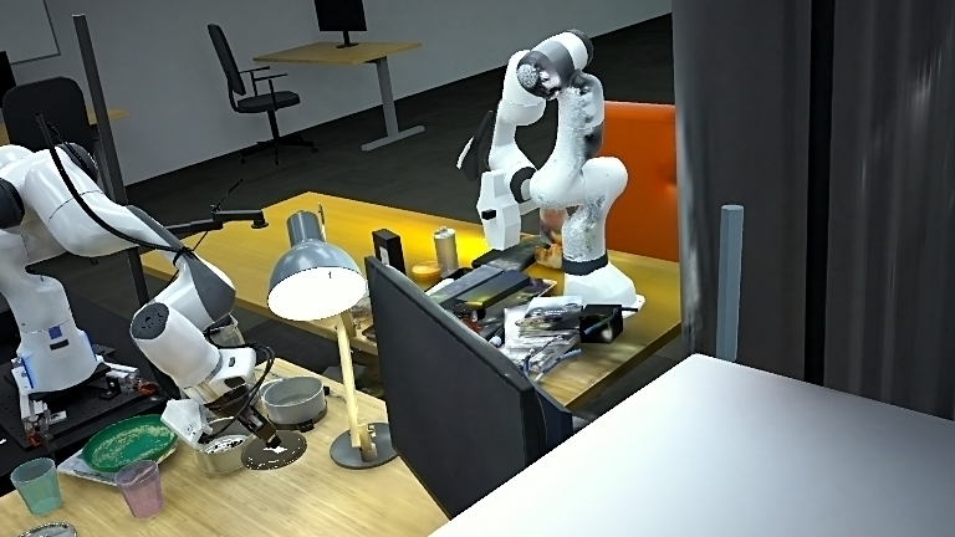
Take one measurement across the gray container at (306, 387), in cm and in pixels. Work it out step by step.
True span: about 11.9 cm
Edge pixels: (267, 410), (325, 399)
Span in the image = sqrt((325 - 267)^2 + (410 - 399)^2) = 59 px
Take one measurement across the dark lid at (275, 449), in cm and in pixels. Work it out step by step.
True span: about 11.9 cm
Edge pixels: (241, 461), (305, 440)
Span in the image = sqrt((305 - 241)^2 + (461 - 440)^2) = 67 px
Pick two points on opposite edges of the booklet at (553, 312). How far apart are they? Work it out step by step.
True span: about 14.2 cm
Edge pixels: (524, 314), (580, 312)
Span in the image = sqrt((580 - 524)^2 + (314 - 312)^2) = 56 px
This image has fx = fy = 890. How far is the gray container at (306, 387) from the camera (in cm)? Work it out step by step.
Depth = focal length * true span / span in the image = 890 * 11.9 / 59 = 179.5 cm
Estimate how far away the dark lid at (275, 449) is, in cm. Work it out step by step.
Depth = focal length * true span / span in the image = 890 * 11.9 / 67 = 158.1 cm
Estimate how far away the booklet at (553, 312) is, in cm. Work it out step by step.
Depth = focal length * true span / span in the image = 890 * 14.2 / 56 = 225.7 cm
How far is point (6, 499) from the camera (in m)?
1.710
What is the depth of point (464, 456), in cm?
115.6
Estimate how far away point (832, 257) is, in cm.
111.9
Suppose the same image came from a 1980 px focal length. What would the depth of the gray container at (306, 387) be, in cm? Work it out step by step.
Depth = focal length * true span / span in the image = 1980 * 11.9 / 59 = 399.4 cm
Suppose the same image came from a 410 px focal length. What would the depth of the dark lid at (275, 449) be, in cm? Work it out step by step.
Depth = focal length * true span / span in the image = 410 * 11.9 / 67 = 72.8 cm
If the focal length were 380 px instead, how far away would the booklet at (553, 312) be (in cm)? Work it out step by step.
Depth = focal length * true span / span in the image = 380 * 14.2 / 56 = 96.4 cm
